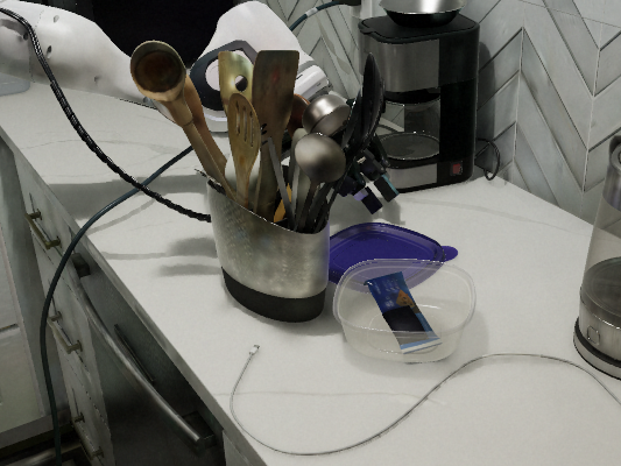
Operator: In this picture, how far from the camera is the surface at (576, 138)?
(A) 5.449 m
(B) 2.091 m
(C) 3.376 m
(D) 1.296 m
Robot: D
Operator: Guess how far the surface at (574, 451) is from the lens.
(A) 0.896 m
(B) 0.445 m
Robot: A
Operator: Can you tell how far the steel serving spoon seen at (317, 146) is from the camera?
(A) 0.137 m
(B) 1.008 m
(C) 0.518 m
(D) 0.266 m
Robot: B
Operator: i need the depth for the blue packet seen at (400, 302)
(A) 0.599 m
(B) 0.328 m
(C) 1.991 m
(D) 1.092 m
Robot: D
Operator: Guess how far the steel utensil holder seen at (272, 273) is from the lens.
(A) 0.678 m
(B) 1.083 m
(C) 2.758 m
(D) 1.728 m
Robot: B
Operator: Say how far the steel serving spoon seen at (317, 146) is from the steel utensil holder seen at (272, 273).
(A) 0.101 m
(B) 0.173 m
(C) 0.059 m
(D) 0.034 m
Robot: B
